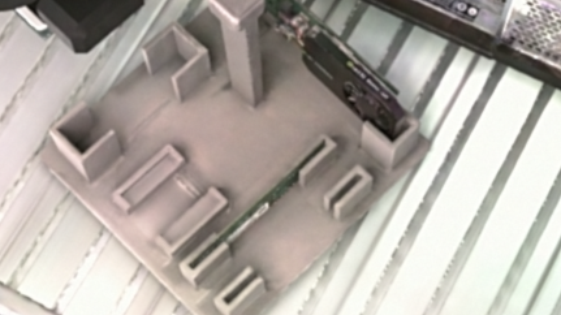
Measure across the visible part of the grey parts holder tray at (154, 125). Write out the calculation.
True size ≈ 20.4 cm
Opposite edges: (141, 49), (330, 245)
Size in pixels = √((330 - 141)² + (245 - 49)²) = 272 px
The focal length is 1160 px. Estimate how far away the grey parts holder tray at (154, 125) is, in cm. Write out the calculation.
Depth = focal length · true size / size in pixels = 1160 · 20.4 / 272 = 87.0 cm
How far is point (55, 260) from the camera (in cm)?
86.4
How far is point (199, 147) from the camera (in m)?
0.882
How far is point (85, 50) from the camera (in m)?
0.747
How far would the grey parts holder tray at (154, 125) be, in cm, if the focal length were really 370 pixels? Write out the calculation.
Depth = focal length · true size / size in pixels = 370 · 20.4 / 272 = 27.7 cm
